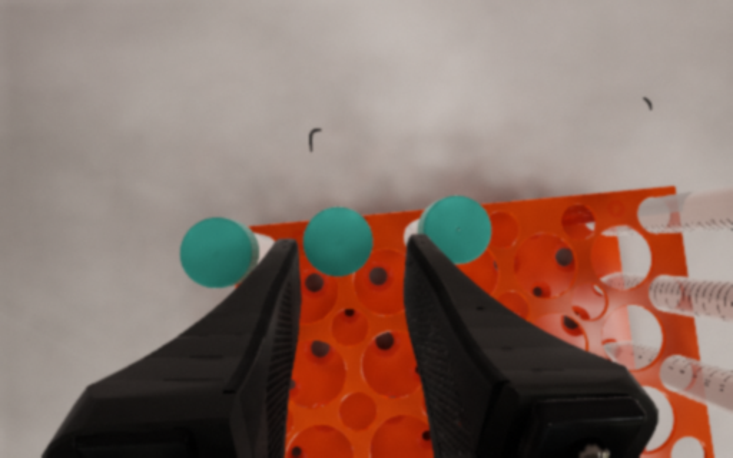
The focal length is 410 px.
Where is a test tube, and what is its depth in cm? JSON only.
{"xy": [707, 211], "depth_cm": 15.5}
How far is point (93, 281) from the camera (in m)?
0.235
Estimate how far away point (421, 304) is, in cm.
10.3
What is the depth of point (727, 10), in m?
0.262
